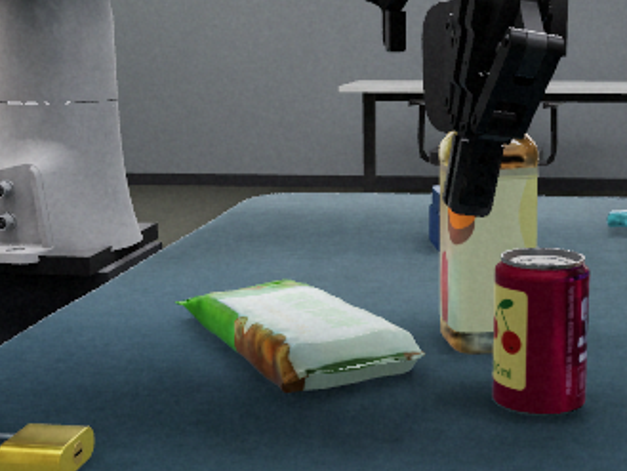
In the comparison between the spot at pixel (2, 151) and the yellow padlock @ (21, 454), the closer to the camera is the yellow padlock @ (21, 454).
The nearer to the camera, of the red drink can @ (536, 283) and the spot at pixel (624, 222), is the red drink can @ (536, 283).
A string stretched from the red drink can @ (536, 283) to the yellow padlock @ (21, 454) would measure 270 millimeters.
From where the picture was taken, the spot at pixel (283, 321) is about 633 millimeters away.
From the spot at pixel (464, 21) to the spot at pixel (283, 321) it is 240 millimeters.
